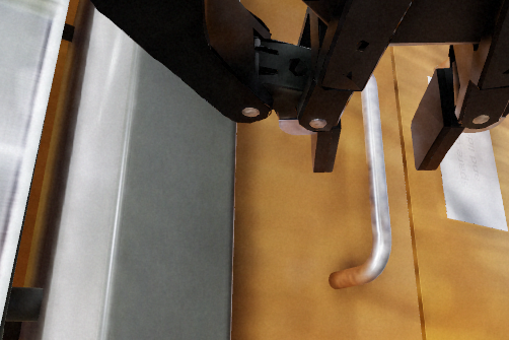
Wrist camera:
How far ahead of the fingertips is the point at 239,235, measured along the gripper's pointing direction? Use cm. 1.5 cm
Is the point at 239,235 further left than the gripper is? yes
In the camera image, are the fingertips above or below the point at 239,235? above
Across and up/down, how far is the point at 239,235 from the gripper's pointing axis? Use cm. left: 5.2 cm; down: 3.1 cm
